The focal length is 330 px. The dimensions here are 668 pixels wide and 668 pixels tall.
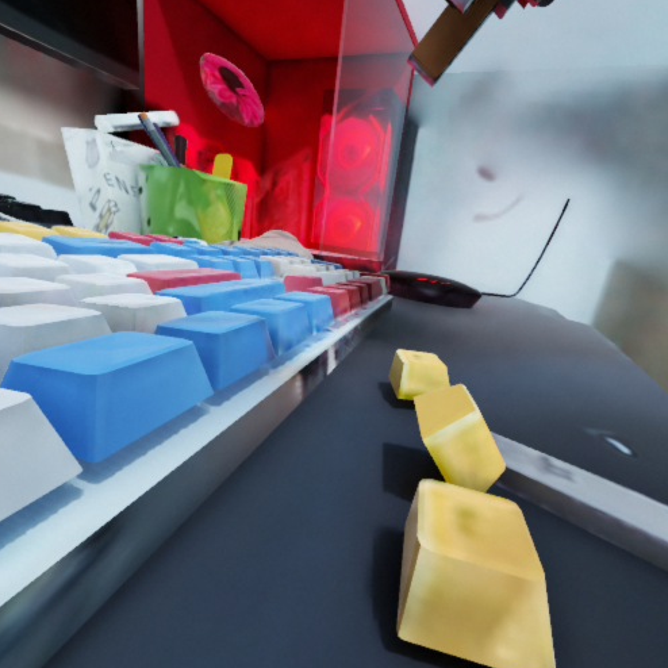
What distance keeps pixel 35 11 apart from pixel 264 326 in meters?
0.446

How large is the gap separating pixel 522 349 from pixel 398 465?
150 millimetres

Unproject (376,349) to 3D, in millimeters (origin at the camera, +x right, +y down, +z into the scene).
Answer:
(22, 7, 153)

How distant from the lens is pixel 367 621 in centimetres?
4.2

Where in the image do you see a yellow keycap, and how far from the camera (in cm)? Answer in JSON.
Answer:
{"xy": [488, 603], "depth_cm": 3.4}

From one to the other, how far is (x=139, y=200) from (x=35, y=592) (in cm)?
41.4

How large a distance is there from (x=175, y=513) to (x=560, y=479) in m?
0.070

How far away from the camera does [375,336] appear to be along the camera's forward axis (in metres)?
0.176

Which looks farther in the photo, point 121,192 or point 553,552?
point 121,192

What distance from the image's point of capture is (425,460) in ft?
0.245

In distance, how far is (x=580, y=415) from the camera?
105 millimetres

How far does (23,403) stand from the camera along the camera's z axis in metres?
0.036

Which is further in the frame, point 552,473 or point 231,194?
point 231,194

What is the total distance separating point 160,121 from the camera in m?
0.367

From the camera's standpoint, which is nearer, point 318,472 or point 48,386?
point 48,386

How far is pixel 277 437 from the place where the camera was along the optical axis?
0.258ft

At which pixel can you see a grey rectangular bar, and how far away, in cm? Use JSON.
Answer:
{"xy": [582, 499], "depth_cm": 5.8}

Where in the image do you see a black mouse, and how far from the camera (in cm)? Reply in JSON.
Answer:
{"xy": [417, 283], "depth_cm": 31.6}

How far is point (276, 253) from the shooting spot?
0.233 metres

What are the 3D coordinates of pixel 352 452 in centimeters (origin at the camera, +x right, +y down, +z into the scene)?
(0.5, 2.7, 7.5)
